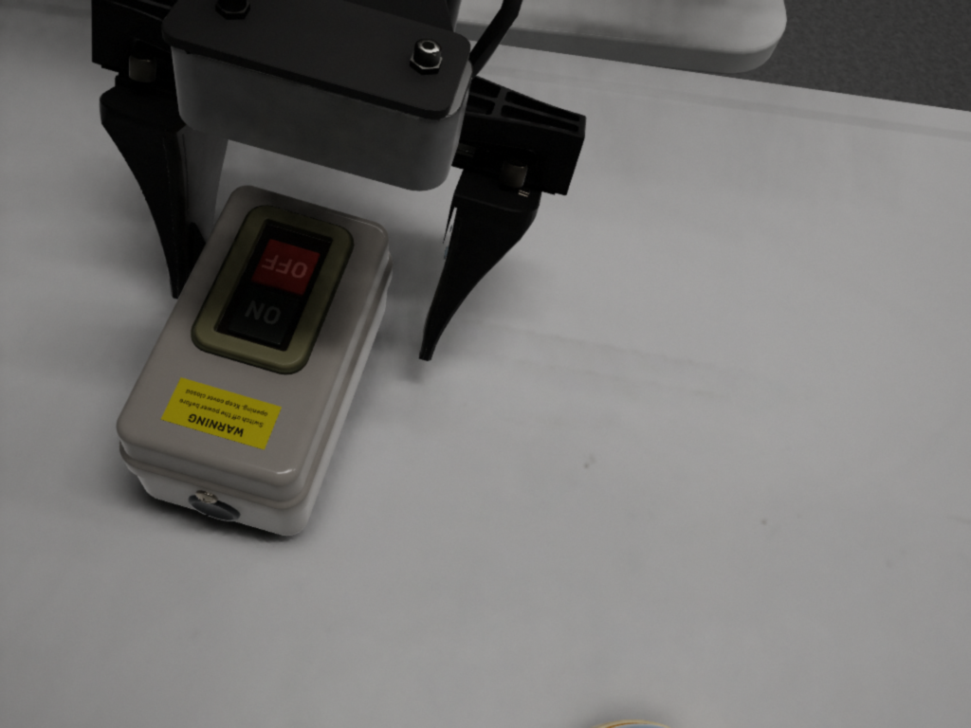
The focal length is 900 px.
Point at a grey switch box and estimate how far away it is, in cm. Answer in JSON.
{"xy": [230, 438], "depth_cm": 24.9}
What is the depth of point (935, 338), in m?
0.366
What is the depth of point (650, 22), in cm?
44.4
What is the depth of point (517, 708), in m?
0.277
